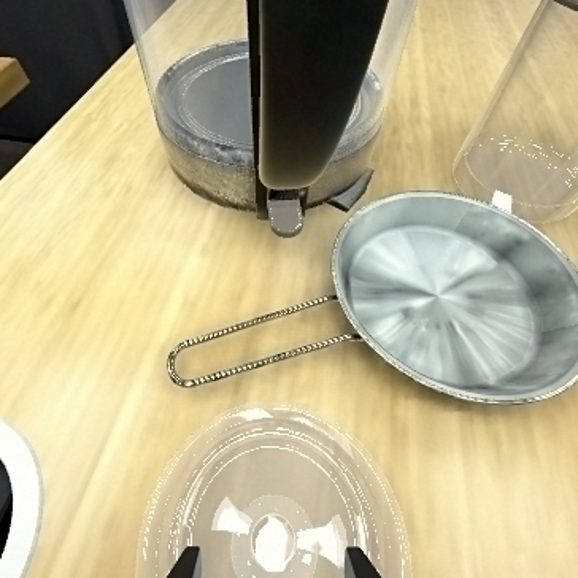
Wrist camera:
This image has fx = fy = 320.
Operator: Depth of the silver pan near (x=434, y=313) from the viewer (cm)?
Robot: 17.5 centimeters.
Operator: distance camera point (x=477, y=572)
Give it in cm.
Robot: 11.9 centimeters.
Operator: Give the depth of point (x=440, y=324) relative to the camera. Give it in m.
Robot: 0.172 meters.
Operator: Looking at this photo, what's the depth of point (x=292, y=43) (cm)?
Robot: 7.6 centimeters.
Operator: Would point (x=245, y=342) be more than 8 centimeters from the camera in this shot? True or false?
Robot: True.
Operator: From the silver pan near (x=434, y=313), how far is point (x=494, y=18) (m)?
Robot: 0.433 meters.
